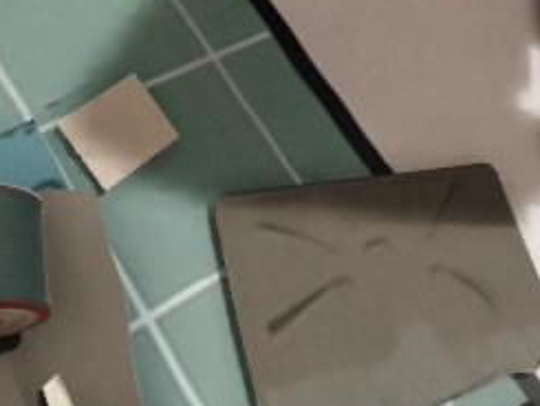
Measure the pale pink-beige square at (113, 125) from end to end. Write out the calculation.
Physical span ≈ 2.3 cm
Edge pixels: (94, 98), (143, 165)
Apparent span = sqrt((143 - 94)^2 + (165 - 98)^2) = 83 px
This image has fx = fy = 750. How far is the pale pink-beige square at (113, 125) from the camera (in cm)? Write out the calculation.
Depth = focal length * physical span / apparent span = 750 * 2.3 / 83 = 20.8 cm
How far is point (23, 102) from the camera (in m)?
0.20
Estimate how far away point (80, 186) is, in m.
0.19
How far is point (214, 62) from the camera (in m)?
0.22
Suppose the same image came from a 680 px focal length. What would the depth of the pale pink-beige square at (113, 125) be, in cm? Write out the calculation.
Depth = focal length * physical span / apparent span = 680 * 2.3 / 83 = 18.8 cm
